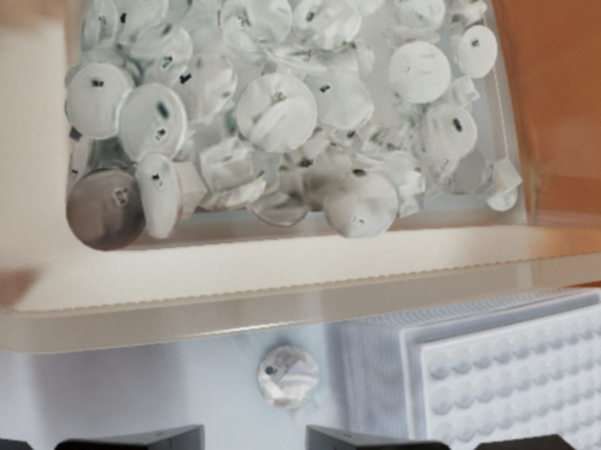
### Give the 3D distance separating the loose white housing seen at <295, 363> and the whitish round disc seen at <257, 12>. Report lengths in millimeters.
approx. 166 millimetres

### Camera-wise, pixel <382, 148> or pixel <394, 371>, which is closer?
pixel <394, 371>

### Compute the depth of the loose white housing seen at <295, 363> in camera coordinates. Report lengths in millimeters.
approx. 244 millimetres

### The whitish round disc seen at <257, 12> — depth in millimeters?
approx. 223 millimetres

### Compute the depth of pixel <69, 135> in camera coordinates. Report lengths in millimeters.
approx. 219 millimetres

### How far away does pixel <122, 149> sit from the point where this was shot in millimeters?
approx. 201 millimetres

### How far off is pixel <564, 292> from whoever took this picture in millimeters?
approx. 245 millimetres

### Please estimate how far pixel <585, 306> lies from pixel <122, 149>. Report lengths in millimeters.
approx. 235 millimetres

